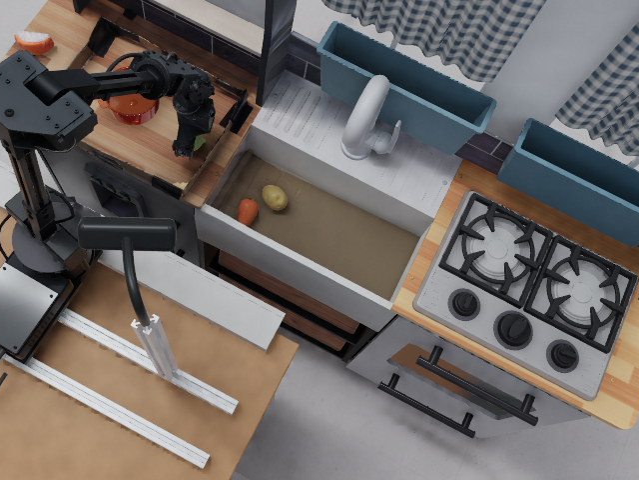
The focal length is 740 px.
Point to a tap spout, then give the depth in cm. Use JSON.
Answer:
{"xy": [361, 113], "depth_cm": 93.6}

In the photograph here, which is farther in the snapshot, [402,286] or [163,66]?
[402,286]

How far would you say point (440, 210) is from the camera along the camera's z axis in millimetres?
1145

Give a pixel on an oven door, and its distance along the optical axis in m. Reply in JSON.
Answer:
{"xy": [481, 406], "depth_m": 1.357}

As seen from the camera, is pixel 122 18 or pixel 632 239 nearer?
pixel 632 239

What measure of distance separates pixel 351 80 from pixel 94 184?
0.517m

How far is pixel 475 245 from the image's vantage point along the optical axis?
111.4 centimetres

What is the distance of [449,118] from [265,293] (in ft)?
1.893

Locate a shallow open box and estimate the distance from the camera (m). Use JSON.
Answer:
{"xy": [161, 183], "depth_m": 1.086}

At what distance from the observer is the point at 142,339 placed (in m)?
0.755

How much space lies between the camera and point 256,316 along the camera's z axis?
1.050m

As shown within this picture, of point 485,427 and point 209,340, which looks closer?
point 209,340

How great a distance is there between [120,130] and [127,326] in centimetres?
30.4

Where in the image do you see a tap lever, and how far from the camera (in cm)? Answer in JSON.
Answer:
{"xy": [385, 139], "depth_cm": 110.0}

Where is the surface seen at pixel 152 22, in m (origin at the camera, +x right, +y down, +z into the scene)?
(-0.272, -0.353, 1.189)

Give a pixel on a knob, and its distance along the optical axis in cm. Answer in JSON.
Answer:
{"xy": [514, 335], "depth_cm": 106.0}

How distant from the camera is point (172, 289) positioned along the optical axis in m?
1.047

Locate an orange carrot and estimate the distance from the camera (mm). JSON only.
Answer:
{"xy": [247, 213], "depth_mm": 1177}

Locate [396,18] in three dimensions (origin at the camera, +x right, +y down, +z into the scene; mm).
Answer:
(99, -284, 948)

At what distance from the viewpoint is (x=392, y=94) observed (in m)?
1.026

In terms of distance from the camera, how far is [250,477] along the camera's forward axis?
4.881 ft

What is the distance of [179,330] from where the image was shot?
1.050 metres

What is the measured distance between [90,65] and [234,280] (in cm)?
49.0
